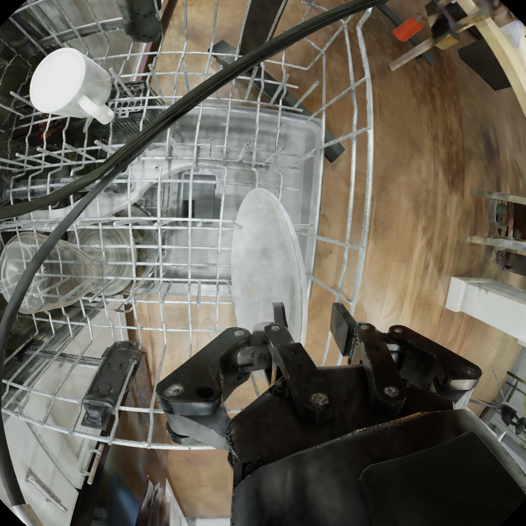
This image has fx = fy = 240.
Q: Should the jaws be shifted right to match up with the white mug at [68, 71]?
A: No
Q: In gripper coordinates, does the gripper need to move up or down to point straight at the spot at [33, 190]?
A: Up
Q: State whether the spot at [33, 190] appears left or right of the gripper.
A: Left
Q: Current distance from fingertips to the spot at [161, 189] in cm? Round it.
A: About 45 cm
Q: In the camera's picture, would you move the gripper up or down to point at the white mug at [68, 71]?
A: Up
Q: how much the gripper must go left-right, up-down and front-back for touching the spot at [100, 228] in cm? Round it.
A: Left 25 cm, up 6 cm, forward 12 cm
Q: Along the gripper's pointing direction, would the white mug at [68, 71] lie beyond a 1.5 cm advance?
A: Yes
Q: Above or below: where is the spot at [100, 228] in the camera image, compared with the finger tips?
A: Above
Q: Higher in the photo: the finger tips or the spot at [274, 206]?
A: The spot at [274, 206]
